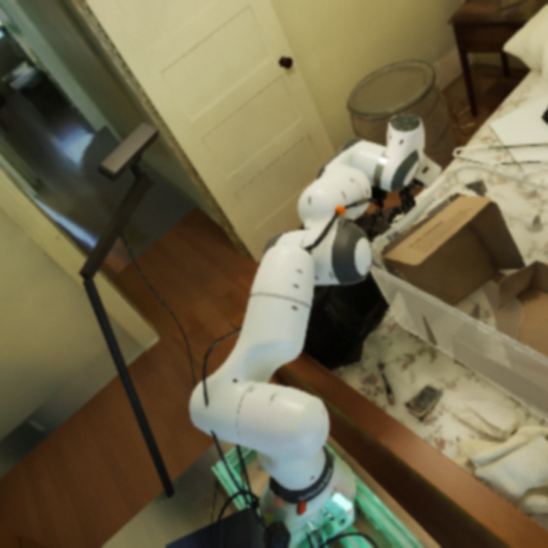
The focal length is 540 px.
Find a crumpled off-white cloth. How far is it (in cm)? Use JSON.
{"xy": [497, 426], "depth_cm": 109.6}
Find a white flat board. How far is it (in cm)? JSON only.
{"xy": [518, 122], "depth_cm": 168.4}
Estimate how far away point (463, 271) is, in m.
1.34
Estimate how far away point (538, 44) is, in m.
1.70
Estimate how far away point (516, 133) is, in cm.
165.8
